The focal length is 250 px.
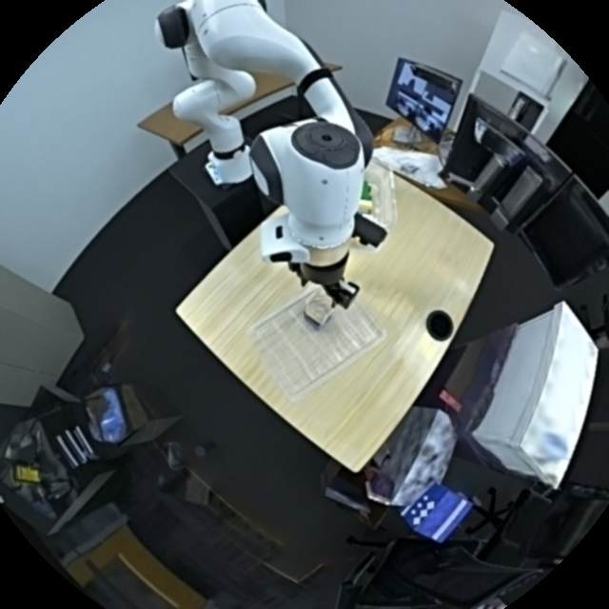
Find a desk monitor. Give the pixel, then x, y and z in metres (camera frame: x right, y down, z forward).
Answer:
[428, 93], at (0.490, -0.832, 0.654)

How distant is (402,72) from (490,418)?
131.5 centimetres

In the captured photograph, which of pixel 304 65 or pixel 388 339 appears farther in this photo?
pixel 388 339

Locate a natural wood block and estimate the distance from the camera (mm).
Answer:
(316,309), 557 mm

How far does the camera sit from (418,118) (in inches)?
31.00

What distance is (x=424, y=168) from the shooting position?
2.871 feet

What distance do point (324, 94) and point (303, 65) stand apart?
59mm

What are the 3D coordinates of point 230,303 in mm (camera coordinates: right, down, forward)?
(-207, -4, 683)

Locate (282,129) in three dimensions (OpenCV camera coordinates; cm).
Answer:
(-2.7, -21.2, 25.3)

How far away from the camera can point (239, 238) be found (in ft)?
4.423

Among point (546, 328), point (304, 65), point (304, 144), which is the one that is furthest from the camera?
point (546, 328)

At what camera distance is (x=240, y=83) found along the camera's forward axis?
0.490 m

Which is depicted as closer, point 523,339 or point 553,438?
point 553,438

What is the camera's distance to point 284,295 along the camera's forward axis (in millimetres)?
685

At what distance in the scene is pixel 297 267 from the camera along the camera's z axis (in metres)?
0.486

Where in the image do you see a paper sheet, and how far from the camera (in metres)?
(434, 181), 0.852 metres

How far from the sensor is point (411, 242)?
731 mm

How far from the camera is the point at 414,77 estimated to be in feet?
2.077

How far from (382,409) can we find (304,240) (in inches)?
18.90

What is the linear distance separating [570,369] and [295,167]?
907 mm
